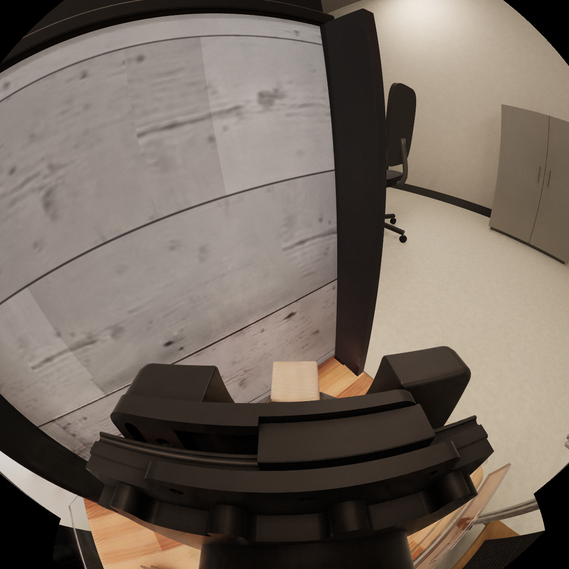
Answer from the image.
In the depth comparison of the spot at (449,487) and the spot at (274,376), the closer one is the spot at (449,487).
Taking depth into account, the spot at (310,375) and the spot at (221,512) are 12 cm apart.
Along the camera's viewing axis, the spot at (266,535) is 3 cm out.
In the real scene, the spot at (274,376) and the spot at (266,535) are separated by 12 cm, point to point.
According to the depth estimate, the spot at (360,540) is 3 cm from the camera.
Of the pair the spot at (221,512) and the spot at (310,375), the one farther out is the spot at (310,375).
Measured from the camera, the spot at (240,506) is 3 cm away.
